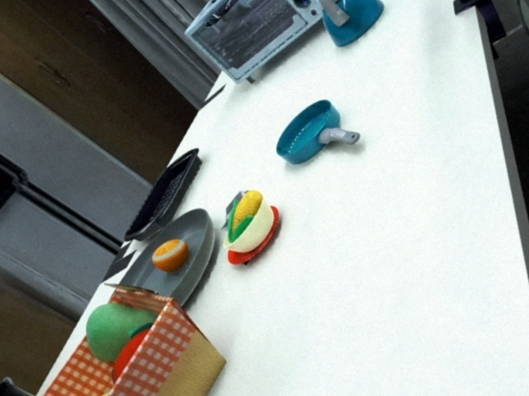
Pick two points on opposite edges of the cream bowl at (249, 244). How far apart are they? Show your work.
Real size ~ 7.0 cm
Edges: (232, 249), (271, 210)
Size in the image = sqrt((271 - 232)**2 + (249 - 210)**2) = 55 px
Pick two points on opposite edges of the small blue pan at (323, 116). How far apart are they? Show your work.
Real size ~ 10.4 cm
Edges: (288, 163), (340, 115)
Size in the image = sqrt((340 - 288)**2 + (163 - 115)**2) = 71 px
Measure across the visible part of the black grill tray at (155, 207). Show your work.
Real size ~ 23.8 cm
Edges: (140, 241), (194, 148)
Size in the image = sqrt((194 - 140)**2 + (241 - 148)**2) = 108 px
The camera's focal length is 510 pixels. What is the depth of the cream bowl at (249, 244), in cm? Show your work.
Distance = focal length * real size / size in the image = 510 * 7.0 / 55 = 64.9 cm
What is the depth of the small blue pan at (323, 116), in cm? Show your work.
Distance = focal length * real size / size in the image = 510 * 10.4 / 71 = 74.7 cm
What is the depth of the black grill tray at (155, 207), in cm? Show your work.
Distance = focal length * real size / size in the image = 510 * 23.8 / 108 = 112.4 cm
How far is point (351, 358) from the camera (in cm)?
42.4
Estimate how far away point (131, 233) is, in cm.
107.8
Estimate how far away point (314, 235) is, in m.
0.60
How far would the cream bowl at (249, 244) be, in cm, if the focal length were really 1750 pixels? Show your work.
Distance = focal length * real size / size in the image = 1750 * 7.0 / 55 = 222.7 cm
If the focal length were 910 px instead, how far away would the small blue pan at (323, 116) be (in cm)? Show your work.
Distance = focal length * real size / size in the image = 910 * 10.4 / 71 = 133.3 cm
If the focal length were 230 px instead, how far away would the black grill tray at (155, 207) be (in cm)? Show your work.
Distance = focal length * real size / size in the image = 230 * 23.8 / 108 = 50.7 cm
